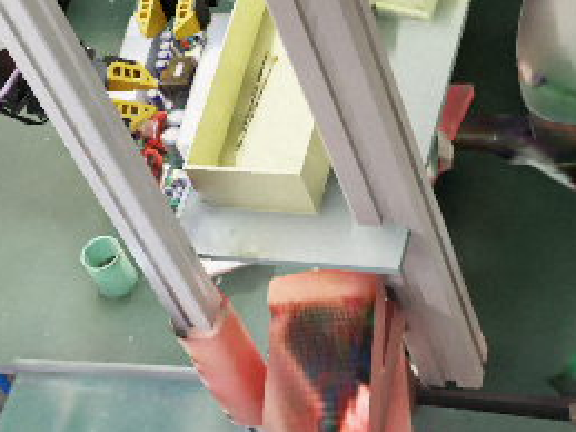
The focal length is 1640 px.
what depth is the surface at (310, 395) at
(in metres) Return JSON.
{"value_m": 1.78}
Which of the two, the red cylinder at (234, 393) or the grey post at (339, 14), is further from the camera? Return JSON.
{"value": "red cylinder"}
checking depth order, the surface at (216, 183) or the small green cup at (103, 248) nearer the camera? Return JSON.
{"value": "surface at (216, 183)"}
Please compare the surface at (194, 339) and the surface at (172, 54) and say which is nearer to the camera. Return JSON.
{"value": "surface at (194, 339)"}
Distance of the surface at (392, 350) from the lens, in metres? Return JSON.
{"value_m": 1.87}
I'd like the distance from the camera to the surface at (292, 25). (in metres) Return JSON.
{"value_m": 1.53}
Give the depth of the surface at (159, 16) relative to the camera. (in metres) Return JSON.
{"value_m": 2.20}
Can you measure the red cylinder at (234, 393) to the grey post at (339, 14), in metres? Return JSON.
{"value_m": 0.62}
